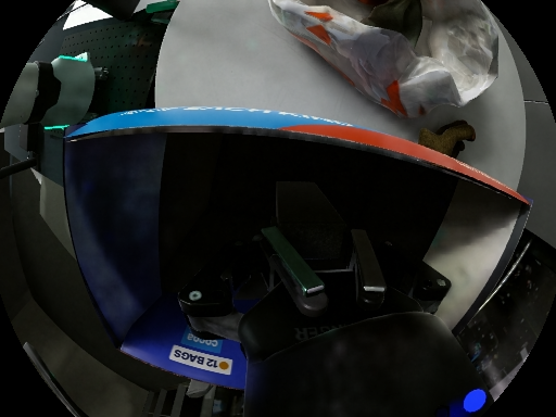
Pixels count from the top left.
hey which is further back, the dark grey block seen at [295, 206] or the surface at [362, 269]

Probably the dark grey block seen at [295, 206].

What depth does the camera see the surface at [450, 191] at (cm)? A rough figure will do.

I'd say 13 centimetres.

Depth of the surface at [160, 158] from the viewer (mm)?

It's about 98 millimetres away.

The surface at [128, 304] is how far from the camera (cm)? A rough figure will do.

Looks like 9 centimetres.

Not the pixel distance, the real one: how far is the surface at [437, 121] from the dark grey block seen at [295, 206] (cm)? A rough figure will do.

roughly 30 centimetres

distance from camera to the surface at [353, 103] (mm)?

It's roughly 237 millimetres from the lens.

